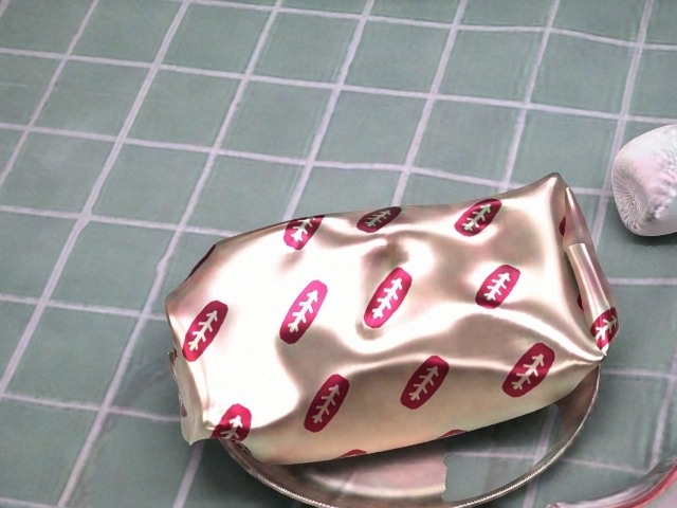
**Question:** Does the surface at (367, 125) sit beyond the 0.7 m mark from the camera? Answer in JSON.
**Answer:** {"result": true}

**Question:** Give the depth of the foil package at (294, 372) relative to the camera. Measure in m. Answer in JSON.
**Answer:** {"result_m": 0.746}

**Question:** What is the distance between the camera and the surface at (289, 182)? Measure in m. Answer in JSON.
**Answer:** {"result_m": 0.884}

